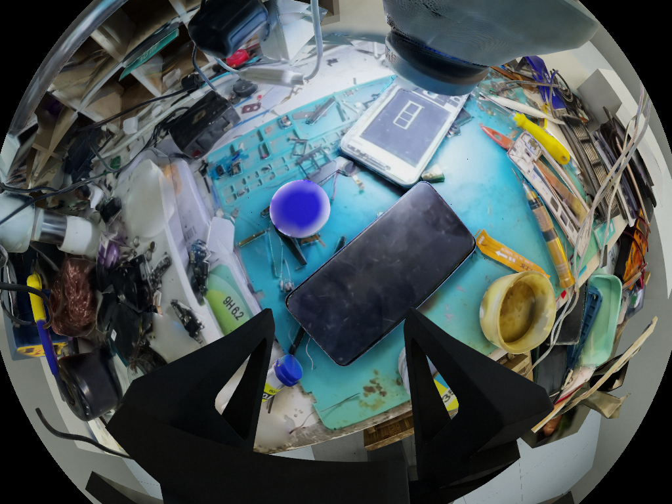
Who is nearer to the camera, the yellow tub at (522, 315) or the mint green tray at (596, 282)?
=> the yellow tub
Who is nearer to the camera, the spot at pixel (322, 218) or the spot at pixel (319, 130)?
=> the spot at pixel (322, 218)
Who is nearer to the camera, the spot at pixel (241, 263) or the spot at pixel (594, 324)?
=> the spot at pixel (241, 263)
Who is nearer to the camera, the blue round cap at (298, 198) or the spot at pixel (210, 413)?
=> the spot at pixel (210, 413)
From where this photo was taken, how far away is the spot at pixel (393, 174) (metres)? Round it.
=> 0.19 metres
